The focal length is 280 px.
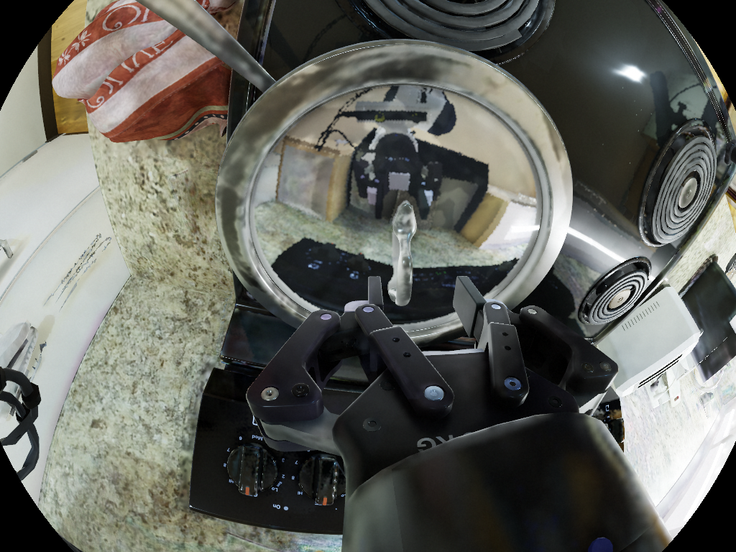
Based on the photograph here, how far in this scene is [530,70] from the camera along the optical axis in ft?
0.54

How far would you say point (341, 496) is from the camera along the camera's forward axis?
22.7 cm

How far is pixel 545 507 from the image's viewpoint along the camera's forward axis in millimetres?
24

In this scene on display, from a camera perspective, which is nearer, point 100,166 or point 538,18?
point 538,18

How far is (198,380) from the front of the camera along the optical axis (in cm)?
34.4

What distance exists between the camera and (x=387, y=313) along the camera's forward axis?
0.937 feet

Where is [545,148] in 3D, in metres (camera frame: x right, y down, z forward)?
(0.128, -0.091, 0.156)

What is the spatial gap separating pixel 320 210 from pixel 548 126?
0.582 ft

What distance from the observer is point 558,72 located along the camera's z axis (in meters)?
0.16

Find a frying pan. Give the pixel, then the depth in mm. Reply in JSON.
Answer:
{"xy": [202, 28], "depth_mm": 92}

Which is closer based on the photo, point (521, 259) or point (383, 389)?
point (383, 389)

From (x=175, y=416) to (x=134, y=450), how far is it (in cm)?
8.7

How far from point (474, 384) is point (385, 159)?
145 millimetres

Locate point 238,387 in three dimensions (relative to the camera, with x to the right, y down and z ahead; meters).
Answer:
(-0.144, 0.124, 0.270)

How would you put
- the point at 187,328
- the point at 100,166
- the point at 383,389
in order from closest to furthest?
the point at 383,389 → the point at 100,166 → the point at 187,328

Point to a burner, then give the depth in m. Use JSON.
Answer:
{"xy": [509, 29], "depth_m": 0.132}

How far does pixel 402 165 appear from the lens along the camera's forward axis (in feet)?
0.57

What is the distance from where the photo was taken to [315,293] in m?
0.27

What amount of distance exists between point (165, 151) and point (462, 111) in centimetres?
33.9
